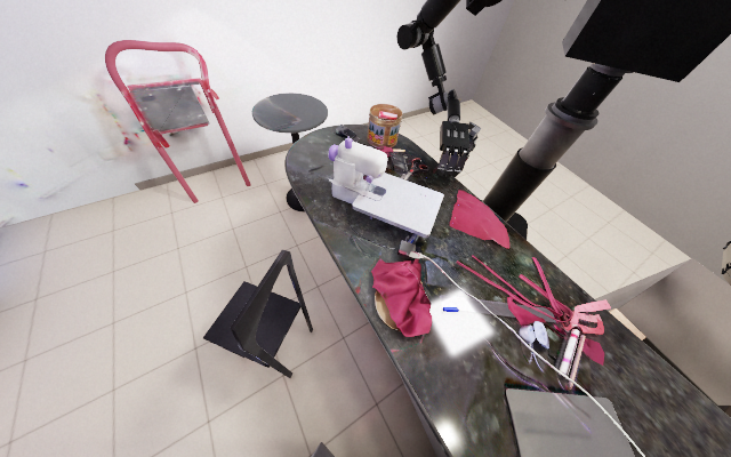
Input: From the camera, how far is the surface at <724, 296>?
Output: around 827 millimeters
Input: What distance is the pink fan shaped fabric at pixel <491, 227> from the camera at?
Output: around 850 millimeters
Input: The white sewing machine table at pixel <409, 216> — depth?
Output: around 765 millimeters
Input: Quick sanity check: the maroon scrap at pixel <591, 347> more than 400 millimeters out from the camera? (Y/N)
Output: Y
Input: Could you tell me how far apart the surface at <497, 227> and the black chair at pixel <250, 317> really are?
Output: around 838 millimeters
